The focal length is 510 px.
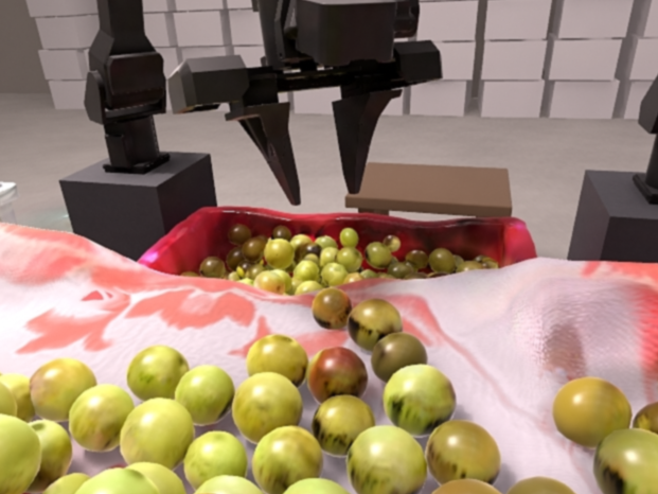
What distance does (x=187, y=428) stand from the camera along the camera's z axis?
0.227 meters

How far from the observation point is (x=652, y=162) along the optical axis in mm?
514

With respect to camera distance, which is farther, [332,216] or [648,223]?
[332,216]

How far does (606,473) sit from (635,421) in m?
0.045

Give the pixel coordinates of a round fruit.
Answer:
[389, 464]

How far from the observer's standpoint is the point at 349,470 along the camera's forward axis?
0.691ft

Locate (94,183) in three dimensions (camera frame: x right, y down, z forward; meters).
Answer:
(-0.288, -0.078, 0.622)

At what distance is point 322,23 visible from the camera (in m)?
0.277

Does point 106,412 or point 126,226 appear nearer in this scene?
point 106,412

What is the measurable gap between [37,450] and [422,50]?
32.5 centimetres

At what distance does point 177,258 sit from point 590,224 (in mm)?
451

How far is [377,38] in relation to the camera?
290 mm

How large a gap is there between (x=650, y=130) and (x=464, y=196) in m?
0.378

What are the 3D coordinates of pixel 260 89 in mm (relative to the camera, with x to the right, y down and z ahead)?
(-44, -99, 324)

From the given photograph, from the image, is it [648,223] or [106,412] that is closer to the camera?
[106,412]

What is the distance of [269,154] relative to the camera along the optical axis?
36.0cm

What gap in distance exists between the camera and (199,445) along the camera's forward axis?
217 mm

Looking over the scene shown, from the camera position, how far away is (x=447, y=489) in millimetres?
178
